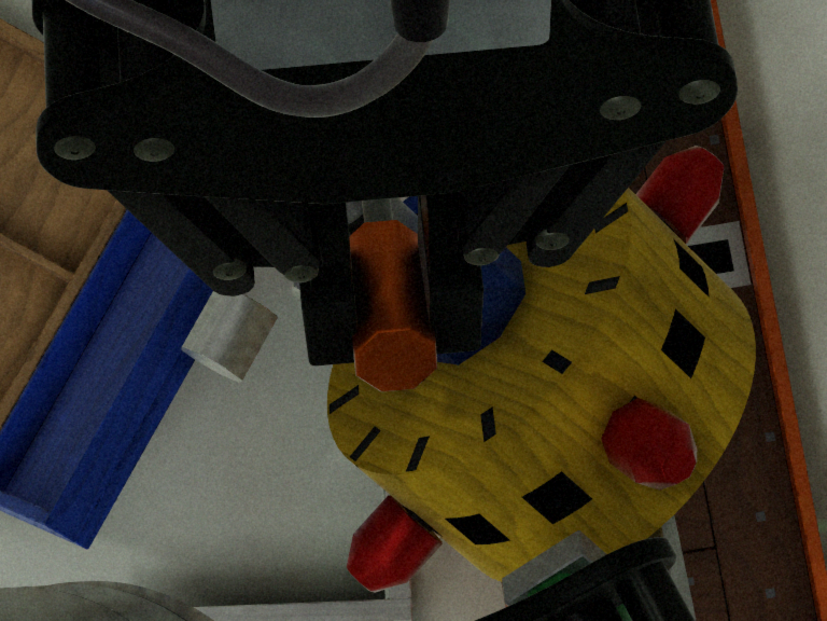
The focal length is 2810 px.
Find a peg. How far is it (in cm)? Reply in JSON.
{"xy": [661, 447], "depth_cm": 45.7}
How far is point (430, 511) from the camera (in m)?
0.486
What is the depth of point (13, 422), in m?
0.618
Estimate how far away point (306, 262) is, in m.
0.393
